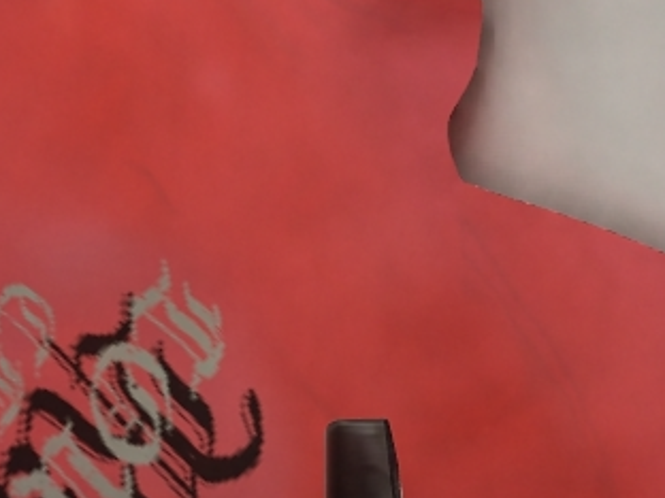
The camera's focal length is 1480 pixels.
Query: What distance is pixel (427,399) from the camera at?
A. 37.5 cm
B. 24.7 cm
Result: A.
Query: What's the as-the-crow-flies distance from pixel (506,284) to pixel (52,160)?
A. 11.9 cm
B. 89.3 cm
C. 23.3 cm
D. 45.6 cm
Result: A.
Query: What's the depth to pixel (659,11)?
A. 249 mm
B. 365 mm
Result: B.
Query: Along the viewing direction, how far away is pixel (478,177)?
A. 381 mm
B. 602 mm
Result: A.
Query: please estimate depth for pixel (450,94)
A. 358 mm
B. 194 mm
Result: A.
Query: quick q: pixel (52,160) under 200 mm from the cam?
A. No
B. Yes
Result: A.
